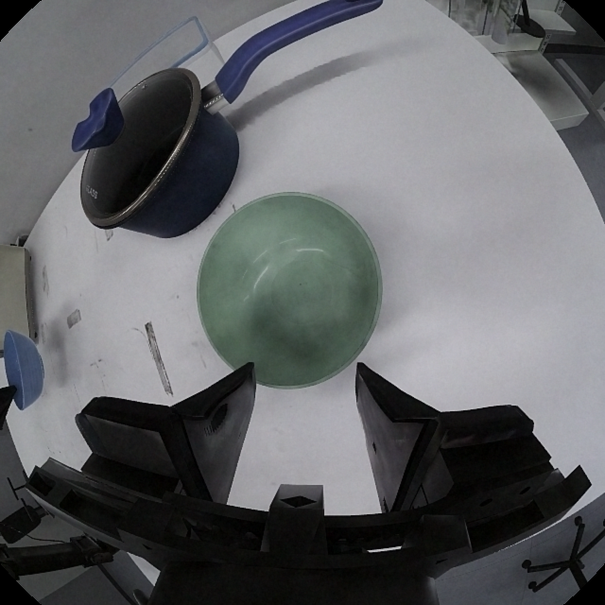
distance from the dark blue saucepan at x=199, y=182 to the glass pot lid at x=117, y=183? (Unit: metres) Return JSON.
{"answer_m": 0.073}
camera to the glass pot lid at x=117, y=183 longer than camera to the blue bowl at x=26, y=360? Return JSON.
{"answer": false}
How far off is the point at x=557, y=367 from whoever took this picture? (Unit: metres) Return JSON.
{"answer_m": 0.166}
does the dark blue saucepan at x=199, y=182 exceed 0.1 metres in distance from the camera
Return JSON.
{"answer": true}
